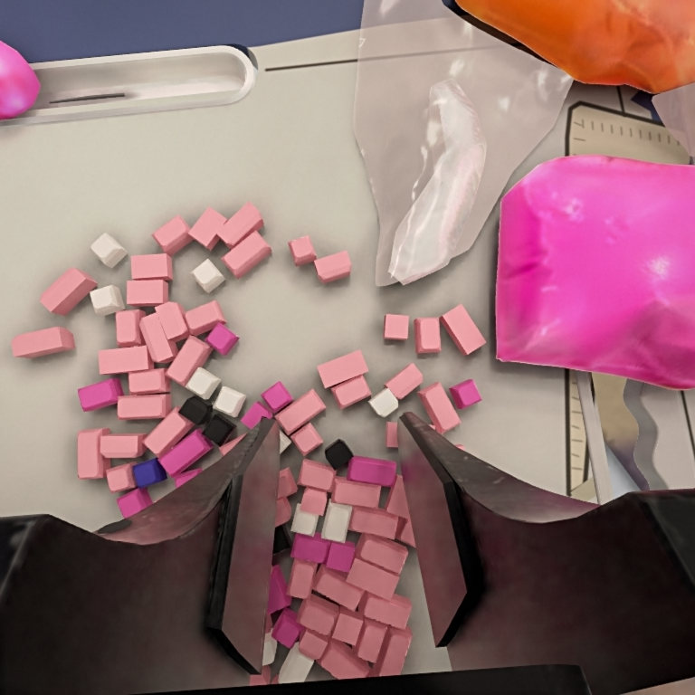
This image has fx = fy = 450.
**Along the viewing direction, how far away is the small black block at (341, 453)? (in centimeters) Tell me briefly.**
Looks like 15.4 cm.

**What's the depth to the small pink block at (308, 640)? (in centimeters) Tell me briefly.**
The depth is 14.8 cm.

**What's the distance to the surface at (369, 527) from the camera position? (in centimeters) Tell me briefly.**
Roughly 15.3 cm from the viewpoint.

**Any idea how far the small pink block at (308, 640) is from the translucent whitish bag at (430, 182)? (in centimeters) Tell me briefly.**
Around 15.7 cm.

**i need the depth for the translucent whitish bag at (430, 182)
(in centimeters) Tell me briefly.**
Estimated at 15.1 cm.

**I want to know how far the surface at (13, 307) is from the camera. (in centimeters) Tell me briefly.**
Somewhere near 16.3 cm.

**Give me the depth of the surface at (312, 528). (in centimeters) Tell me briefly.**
15.2 cm, roughly.

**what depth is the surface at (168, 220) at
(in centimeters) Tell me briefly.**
Approximately 16.8 cm.

